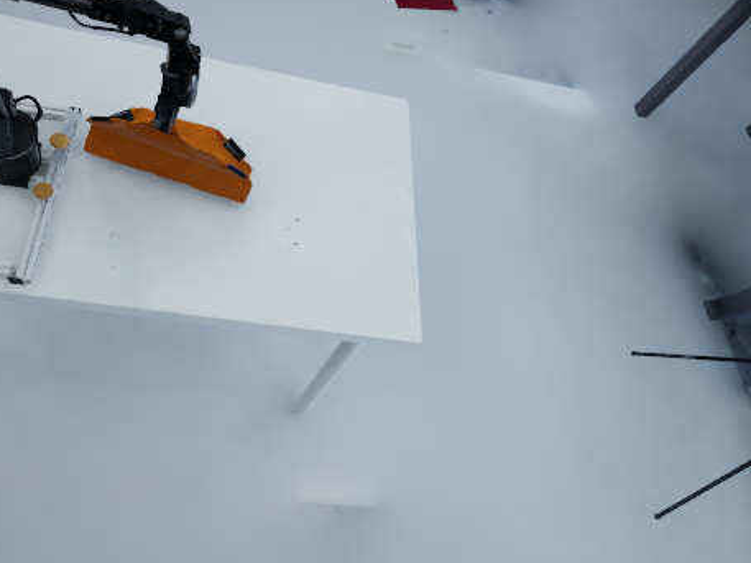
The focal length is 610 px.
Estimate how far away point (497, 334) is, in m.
1.938
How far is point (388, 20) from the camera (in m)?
2.630
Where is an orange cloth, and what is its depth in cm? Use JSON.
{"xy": [133, 146], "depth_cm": 102.6}
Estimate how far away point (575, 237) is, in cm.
223.7
